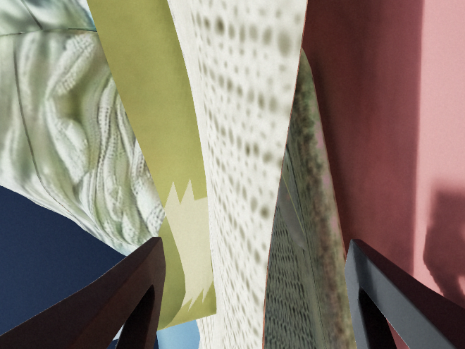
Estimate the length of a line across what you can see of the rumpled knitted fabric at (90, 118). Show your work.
True span ≈ 41.6 cm
Opposite edges: (80, 30), (104, 234)
Span in the image = √((104 − 80)² + (234 − 30)²) = 205 px
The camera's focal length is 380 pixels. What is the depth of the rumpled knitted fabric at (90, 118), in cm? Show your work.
Depth = focal length × true span ÷ span in the image = 380 × 41.6 ÷ 205 = 77.1 cm
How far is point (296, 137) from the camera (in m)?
0.175
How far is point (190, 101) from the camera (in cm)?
22.3
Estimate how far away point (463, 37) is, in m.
0.081
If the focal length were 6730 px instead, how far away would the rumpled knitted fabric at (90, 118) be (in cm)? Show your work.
Depth = focal length × true span ÷ span in the image = 6730 × 41.6 ÷ 205 = 1365.7 cm
